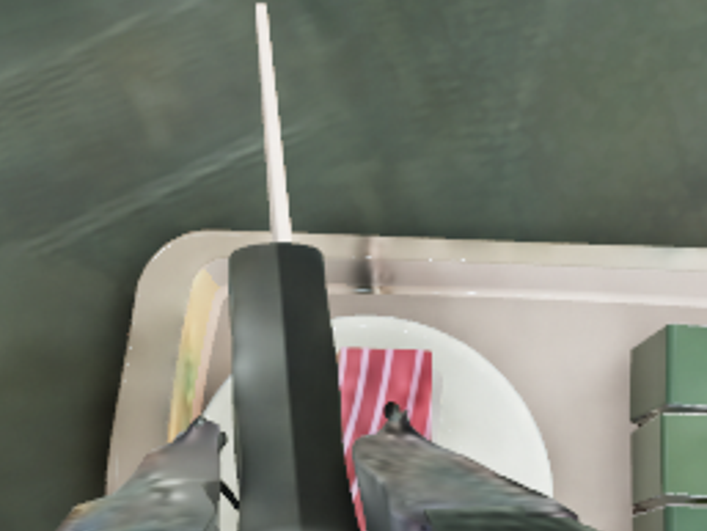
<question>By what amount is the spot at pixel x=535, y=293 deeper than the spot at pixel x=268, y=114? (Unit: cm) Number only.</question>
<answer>19.6</answer>
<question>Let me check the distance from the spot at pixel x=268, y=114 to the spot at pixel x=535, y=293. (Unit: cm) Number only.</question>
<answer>20.9</answer>
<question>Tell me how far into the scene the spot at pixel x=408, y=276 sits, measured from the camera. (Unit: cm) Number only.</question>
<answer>39.2</answer>
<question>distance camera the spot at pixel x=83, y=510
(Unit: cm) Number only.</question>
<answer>12.3</answer>
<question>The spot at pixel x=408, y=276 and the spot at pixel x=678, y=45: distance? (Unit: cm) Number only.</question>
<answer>10.9</answer>
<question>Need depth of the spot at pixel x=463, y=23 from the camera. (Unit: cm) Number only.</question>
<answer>41.9</answer>
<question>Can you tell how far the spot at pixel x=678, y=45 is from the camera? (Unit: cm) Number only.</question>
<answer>42.0</answer>
